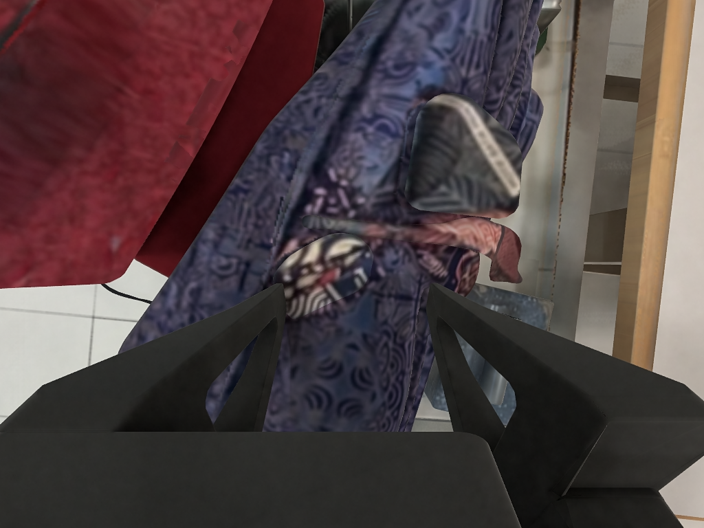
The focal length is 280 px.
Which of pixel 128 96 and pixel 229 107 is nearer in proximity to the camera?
pixel 128 96

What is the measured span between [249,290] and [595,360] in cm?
11.9

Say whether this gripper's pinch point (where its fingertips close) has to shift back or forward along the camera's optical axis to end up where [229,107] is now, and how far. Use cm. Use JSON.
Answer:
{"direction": "forward", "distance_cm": 9.0}

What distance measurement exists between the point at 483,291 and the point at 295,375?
23.4 centimetres

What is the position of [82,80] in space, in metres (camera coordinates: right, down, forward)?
(-0.107, -0.073, 0.110)

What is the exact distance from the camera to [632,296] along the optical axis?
235mm

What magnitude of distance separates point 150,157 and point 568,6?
480 mm

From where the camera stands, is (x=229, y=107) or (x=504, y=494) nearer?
(x=504, y=494)

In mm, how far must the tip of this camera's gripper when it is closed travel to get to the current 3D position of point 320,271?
19

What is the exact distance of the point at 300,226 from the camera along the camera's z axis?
13.0 centimetres

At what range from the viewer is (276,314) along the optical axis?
105mm

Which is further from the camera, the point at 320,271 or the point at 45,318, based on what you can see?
the point at 45,318

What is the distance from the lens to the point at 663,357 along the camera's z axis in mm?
226

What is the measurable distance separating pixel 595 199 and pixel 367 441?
1347 mm

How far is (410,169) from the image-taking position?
0.115 m

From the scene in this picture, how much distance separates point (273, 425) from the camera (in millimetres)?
121

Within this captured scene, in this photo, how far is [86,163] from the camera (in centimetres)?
12.0

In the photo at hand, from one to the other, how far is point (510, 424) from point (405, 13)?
161mm

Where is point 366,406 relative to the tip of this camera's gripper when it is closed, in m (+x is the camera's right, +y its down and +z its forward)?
(0.004, 0.048, 0.001)

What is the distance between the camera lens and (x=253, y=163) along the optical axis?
0.139 m

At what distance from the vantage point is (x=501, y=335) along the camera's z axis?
2.51 inches

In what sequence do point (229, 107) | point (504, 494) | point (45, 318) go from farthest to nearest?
point (45, 318), point (229, 107), point (504, 494)

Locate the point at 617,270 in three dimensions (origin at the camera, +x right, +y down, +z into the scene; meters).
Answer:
(0.752, 0.019, 0.786)

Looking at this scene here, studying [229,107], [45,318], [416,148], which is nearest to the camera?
[416,148]

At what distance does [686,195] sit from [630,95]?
3.001 ft

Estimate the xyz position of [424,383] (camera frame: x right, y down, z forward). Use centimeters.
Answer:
(4.0, 6.5, 15.2)

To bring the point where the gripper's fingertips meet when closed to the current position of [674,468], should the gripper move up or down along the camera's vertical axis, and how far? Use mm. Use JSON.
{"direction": "down", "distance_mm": 21}
